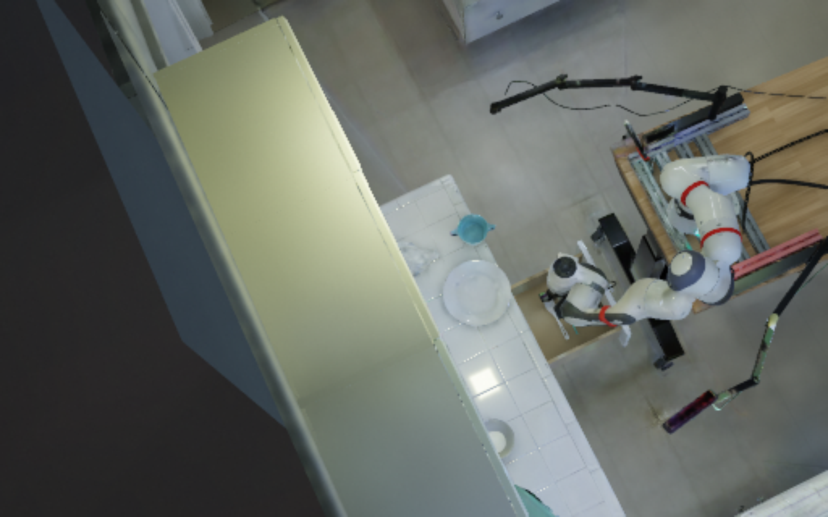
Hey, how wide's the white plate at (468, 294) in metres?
0.21 meters, roughly.
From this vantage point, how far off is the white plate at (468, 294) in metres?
Roughly 3.79 meters.
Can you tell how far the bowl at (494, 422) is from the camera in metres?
It's 3.64 meters away.
